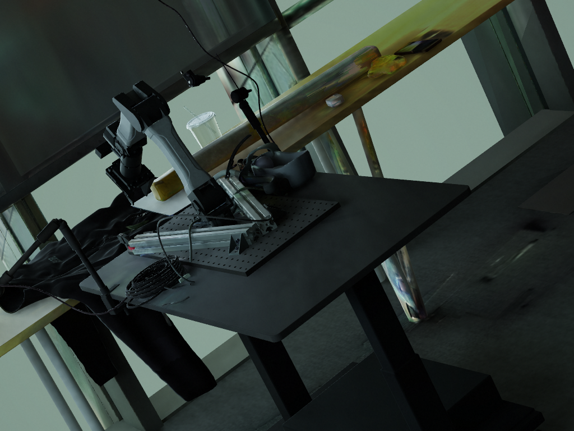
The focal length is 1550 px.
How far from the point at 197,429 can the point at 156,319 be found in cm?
63.9

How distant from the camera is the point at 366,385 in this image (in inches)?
159.33

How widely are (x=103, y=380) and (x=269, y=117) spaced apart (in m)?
0.940

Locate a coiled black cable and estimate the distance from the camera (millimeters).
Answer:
(161, 265), 3799 millimeters

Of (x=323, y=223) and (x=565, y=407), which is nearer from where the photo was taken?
(x=323, y=223)

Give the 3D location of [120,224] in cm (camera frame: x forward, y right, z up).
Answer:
(439.1, -47.3, -2.5)

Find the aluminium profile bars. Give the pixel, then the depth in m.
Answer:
[216, 235], 3.762 m

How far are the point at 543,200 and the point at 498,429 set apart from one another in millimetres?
1465

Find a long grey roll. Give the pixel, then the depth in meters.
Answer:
(325,86), 4.627 meters

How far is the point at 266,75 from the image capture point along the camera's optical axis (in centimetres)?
514.9

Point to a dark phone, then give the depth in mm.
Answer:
(429,43), 4648 mm

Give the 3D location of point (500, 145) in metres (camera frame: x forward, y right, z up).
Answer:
(5.617, 0.776, 0.253)

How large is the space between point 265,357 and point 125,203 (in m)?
0.718

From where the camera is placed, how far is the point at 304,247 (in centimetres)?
357.5

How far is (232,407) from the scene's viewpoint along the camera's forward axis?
474.2cm

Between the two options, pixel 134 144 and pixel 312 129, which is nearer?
pixel 134 144

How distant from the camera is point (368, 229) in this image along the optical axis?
3499 millimetres

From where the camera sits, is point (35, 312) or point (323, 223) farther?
point (35, 312)

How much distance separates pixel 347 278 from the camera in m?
3.308

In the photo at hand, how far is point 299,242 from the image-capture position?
361.8 centimetres

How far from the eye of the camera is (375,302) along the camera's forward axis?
136.46 inches

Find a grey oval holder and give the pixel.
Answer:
(288, 170)
